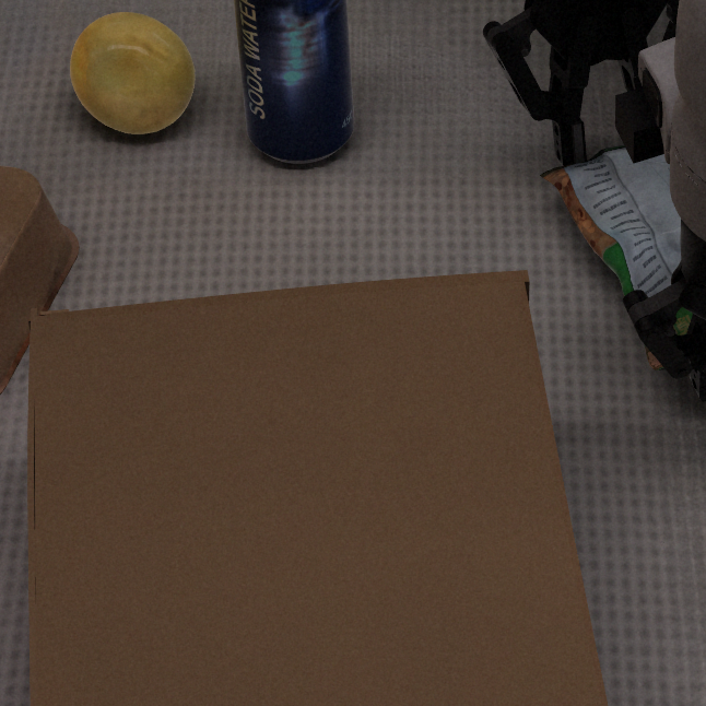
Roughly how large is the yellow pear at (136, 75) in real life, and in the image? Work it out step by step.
Actual size ≈ 7.6 cm
Edge pixels: (78, 37), (185, 108)
Size in the image = √((185 - 78)² + (108 - 37)²) = 128 px
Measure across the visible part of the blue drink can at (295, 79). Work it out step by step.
Actual size ≈ 6.5 cm
Edge pixels: (241, 83), (351, 76)
Size in the image = √((351 - 241)² + (83 - 76)²) = 110 px
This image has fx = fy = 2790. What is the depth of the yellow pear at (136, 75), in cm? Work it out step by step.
Depth = focal length × actual size / size in the image = 2790 × 7.6 / 128 = 165.7 cm
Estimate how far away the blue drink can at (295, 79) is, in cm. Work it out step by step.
Depth = focal length × actual size / size in the image = 2790 × 6.5 / 110 = 164.9 cm
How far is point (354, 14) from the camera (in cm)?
178.6
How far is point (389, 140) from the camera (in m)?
1.694
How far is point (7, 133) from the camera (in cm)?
170.3
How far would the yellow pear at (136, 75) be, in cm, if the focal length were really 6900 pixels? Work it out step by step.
Depth = focal length × actual size / size in the image = 6900 × 7.6 / 128 = 409.7 cm
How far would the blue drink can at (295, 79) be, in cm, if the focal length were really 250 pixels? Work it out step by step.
Depth = focal length × actual size / size in the image = 250 × 6.5 / 110 = 14.8 cm
